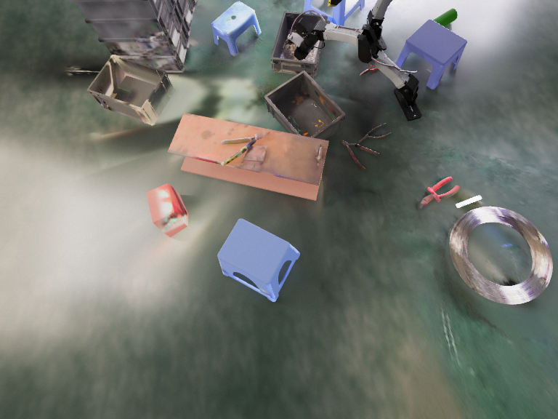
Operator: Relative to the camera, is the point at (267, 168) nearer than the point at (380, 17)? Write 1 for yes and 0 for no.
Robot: 1
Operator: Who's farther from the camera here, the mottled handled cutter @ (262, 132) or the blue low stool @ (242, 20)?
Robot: The blue low stool.
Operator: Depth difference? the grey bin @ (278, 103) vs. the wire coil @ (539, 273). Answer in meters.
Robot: 0.41 m.
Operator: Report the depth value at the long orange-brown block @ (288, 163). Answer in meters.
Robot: 1.49 m.
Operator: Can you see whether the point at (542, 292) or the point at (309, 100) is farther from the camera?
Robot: The point at (309, 100).
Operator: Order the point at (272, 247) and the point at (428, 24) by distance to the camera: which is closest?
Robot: The point at (272, 247).
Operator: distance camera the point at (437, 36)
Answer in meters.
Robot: 1.69 m.
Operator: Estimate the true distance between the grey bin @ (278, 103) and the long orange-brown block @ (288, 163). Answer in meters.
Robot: 0.47 m.
